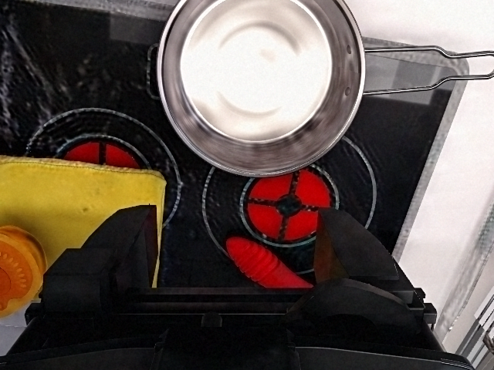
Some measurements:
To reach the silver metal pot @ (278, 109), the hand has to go right.
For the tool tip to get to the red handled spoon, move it 1.3 cm to the right, 6.9 cm down and 9.6 cm forward.
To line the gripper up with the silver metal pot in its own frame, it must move 2.8 cm up.
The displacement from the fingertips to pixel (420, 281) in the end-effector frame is 12.6 cm to the right, 9.8 cm down and 12.2 cm forward.
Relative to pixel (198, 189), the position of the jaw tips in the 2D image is lower.
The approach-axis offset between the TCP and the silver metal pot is 9.6 cm.
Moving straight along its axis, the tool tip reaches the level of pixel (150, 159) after 10.2 cm.
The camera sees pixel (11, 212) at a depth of 24.6 cm.
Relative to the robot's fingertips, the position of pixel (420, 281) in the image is lower.
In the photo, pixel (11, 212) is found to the left of the gripper.
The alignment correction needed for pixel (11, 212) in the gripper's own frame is 13.4 cm to the left and 3.2 cm down.
